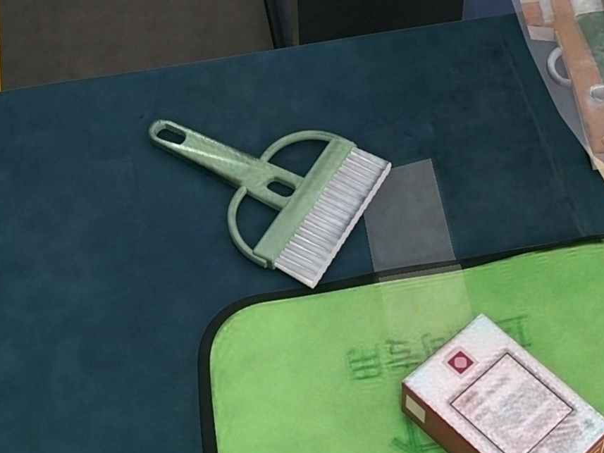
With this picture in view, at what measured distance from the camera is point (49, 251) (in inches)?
40.65

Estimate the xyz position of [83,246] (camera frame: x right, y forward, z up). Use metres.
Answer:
(-0.140, 1.034, -0.013)

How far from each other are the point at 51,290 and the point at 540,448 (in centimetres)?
32.3

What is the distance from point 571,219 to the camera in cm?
103.5

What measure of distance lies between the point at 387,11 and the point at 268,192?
0.37 m

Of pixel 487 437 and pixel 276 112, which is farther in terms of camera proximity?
pixel 276 112

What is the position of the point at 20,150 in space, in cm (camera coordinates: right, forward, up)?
(-18.7, 107.5, 5.1)

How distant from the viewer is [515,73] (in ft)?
3.61

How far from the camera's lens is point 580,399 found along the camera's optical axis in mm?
921

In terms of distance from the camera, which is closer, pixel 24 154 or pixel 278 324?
pixel 278 324

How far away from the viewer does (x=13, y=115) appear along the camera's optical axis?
1091mm

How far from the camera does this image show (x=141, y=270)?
1023 mm

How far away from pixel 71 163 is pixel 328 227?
0.18 m

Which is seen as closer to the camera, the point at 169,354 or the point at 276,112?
the point at 169,354

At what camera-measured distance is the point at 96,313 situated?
100.7 centimetres

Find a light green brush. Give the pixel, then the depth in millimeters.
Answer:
[327,199], 1035 millimeters

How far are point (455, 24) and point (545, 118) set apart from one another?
0.10 meters

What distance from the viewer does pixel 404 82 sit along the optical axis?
109.8 cm
